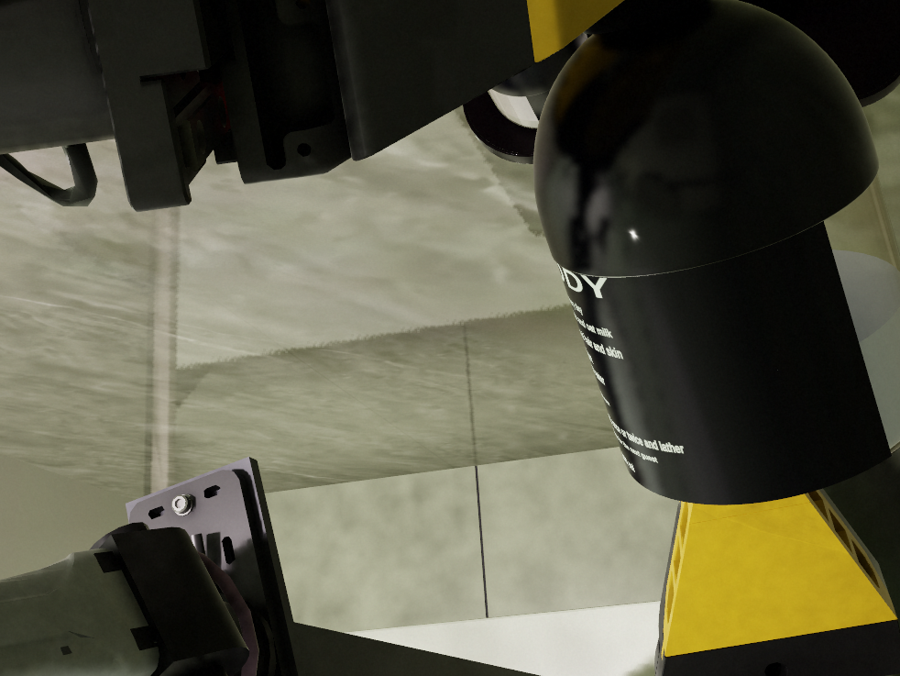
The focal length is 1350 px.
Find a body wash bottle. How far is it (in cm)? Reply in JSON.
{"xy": [773, 183], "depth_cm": 24.1}
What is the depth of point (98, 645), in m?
0.57
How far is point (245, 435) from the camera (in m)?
1.75
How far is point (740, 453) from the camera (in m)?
0.25
